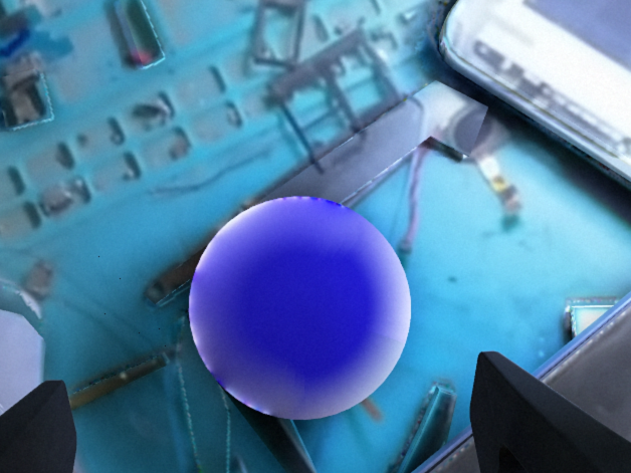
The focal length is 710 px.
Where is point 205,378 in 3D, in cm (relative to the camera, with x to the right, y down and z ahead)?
(-2.8, 3.6, 17.7)

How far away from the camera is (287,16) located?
0.18 meters

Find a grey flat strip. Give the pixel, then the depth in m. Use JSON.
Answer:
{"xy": [427, 114], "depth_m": 0.171}

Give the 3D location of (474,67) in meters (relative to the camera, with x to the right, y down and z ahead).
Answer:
(0.037, -0.039, 0.163)

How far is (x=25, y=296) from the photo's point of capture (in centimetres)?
17.8

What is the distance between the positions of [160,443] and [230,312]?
0.05 metres

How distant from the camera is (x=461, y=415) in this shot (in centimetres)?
17.5

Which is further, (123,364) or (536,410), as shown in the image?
(123,364)

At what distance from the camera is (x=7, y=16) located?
17.8cm

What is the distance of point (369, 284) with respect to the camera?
0.16 meters

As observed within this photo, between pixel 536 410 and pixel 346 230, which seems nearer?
pixel 536 410

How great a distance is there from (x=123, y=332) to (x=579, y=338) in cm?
10.9

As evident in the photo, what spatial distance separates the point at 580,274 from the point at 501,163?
3.3 cm

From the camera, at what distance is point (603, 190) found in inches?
6.85

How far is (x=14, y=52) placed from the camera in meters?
0.18

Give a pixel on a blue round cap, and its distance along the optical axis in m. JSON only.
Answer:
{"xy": [296, 348], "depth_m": 0.156}

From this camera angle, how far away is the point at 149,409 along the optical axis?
0.583 feet

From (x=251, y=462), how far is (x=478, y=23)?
4.69 inches

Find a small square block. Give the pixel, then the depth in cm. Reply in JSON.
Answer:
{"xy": [29, 107], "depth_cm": 17.4}
